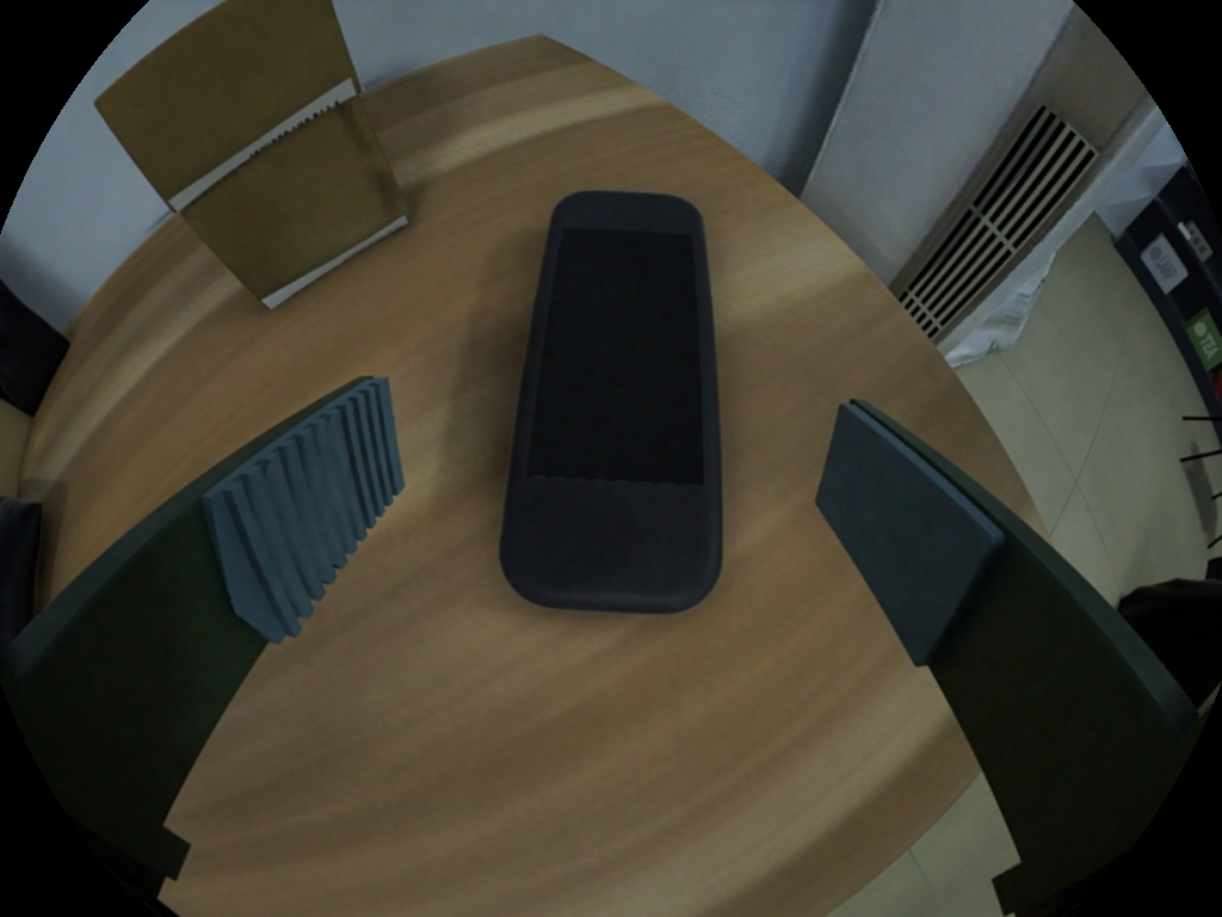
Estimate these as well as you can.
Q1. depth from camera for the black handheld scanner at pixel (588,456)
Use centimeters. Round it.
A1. The black handheld scanner at pixel (588,456) sits about 12 centimeters away.

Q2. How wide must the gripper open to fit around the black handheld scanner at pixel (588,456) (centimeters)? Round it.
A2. I'd estimate 6 centimeters.

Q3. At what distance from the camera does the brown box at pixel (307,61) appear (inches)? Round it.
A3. It's roughly 3 inches from the lens.

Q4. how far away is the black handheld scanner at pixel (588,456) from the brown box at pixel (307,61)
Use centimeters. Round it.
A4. The distance is about 18 centimeters.

